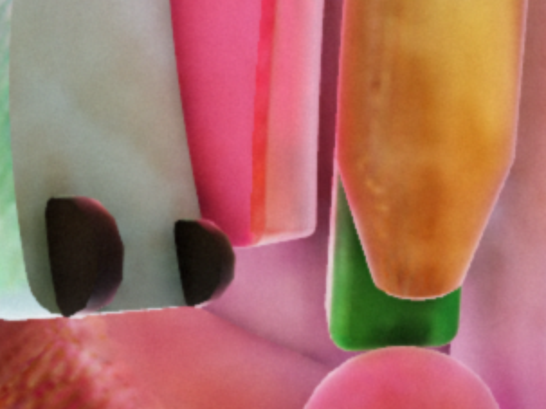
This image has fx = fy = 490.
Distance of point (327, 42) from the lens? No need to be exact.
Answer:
14cm.
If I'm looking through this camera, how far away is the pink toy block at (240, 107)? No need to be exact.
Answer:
9cm.
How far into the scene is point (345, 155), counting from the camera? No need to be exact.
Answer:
9cm.
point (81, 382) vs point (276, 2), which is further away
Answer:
Point (81, 382).
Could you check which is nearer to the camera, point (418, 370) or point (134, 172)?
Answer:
Point (134, 172).
